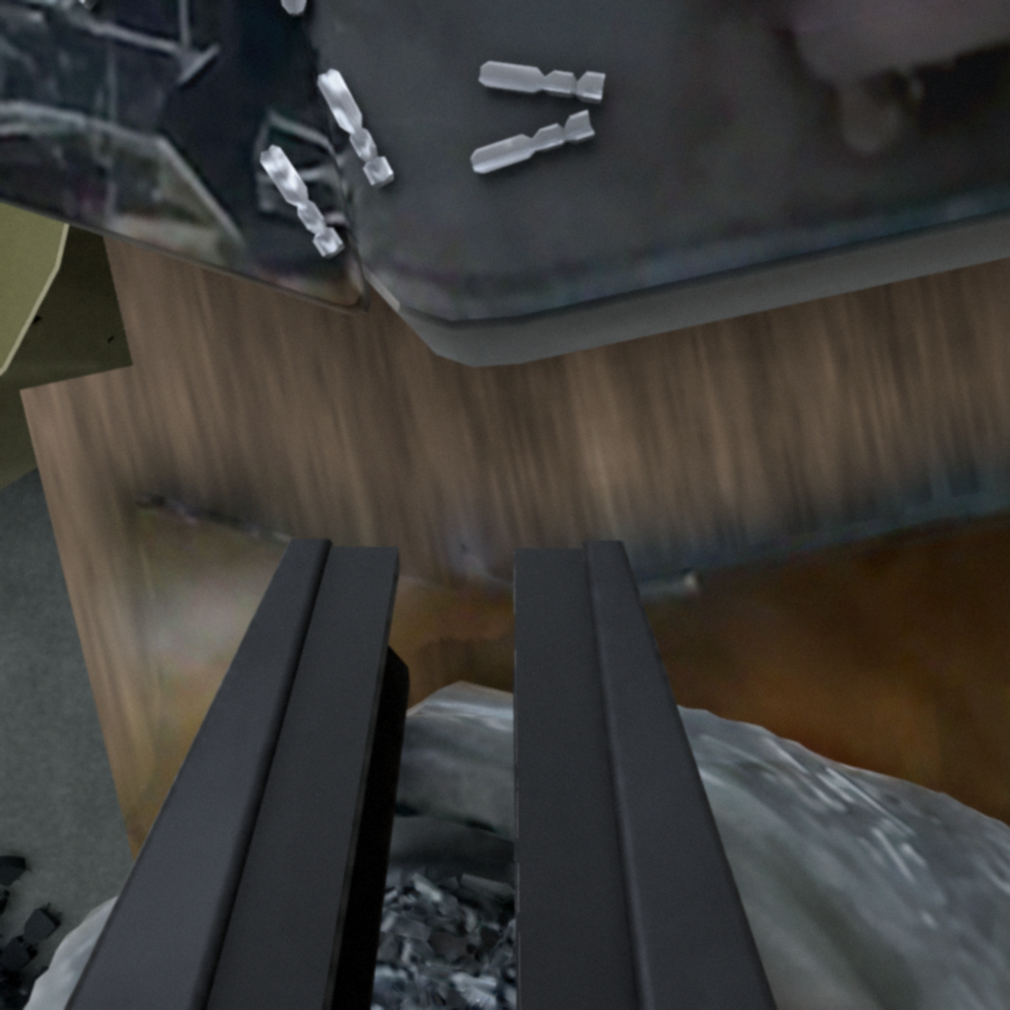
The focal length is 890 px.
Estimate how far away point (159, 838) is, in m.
0.067
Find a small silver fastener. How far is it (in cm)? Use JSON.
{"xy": [296, 196], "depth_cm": 11.9}
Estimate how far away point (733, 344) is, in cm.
18.4
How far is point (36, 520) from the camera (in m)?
0.906
